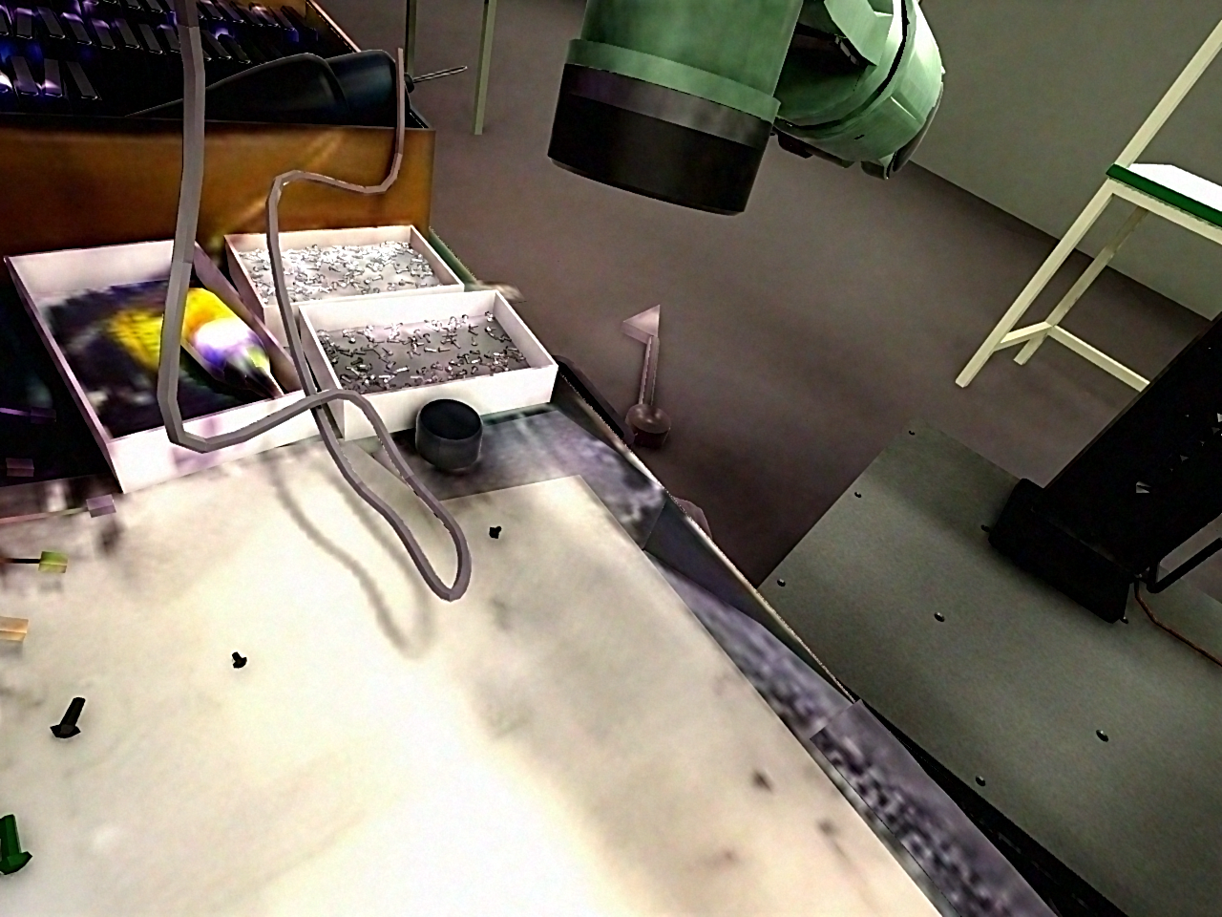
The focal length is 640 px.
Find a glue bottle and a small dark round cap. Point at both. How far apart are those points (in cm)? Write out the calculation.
Glue bottle: at (229, 351), depth ≈ 26.9 cm
Small dark round cap: at (455, 439), depth ≈ 27.9 cm
Difference in the image plane ≈ 9.9 cm
Depth difference = 27.9 - 26.9 = 1.0 cm
Distance = sqrt(difference in the image plane^2 + depth difference^2) = sqrt(9.9^2 + 1.0^2) = 10.0 cm
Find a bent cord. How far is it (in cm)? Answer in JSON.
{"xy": [196, 173], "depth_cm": 14.5}
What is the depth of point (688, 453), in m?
1.439
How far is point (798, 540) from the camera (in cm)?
132.4
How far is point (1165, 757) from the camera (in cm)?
67.8
